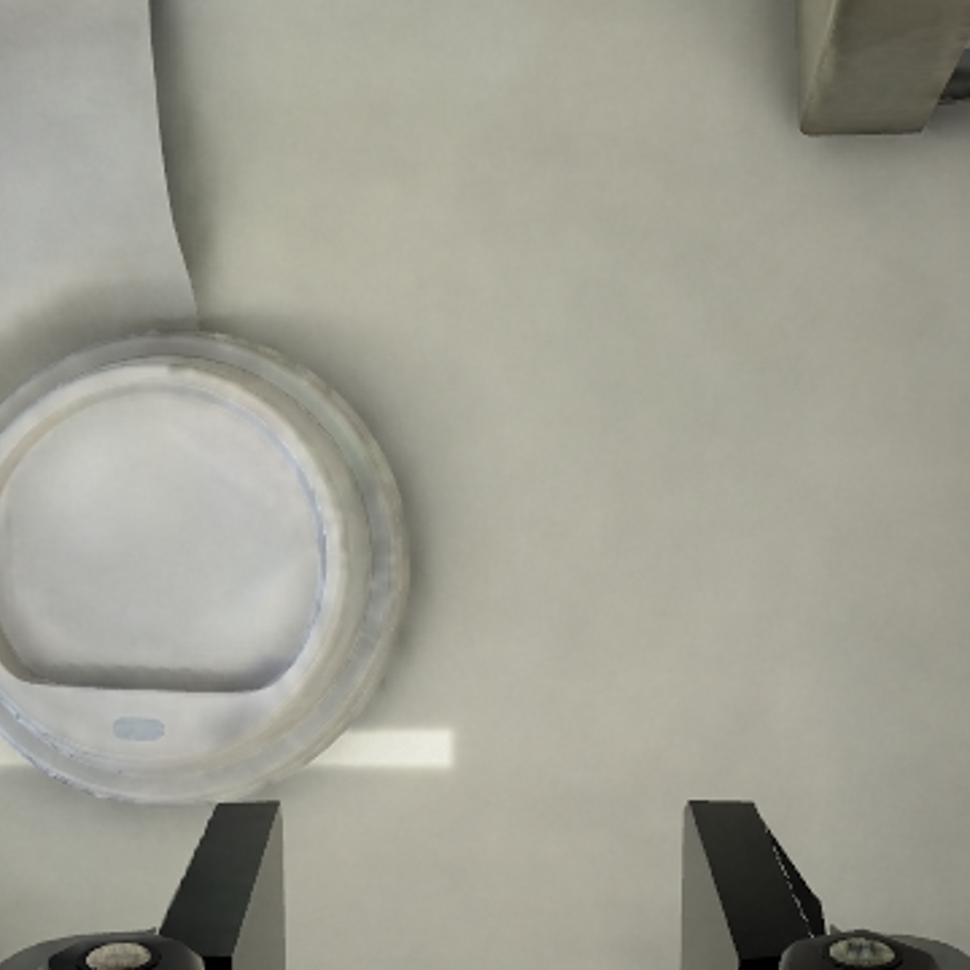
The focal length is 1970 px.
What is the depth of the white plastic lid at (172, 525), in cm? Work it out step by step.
Physical size ≈ 9.0 cm
Edge pixels: (172, 328), (172, 807)
Size in the image = 807 - 328 = 479 px
Distance = focal length * physical size / size in the image = 1970 * 9.0 / 479 = 37.0 cm
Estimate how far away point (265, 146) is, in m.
0.39
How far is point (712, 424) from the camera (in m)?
0.38
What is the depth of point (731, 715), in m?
0.37
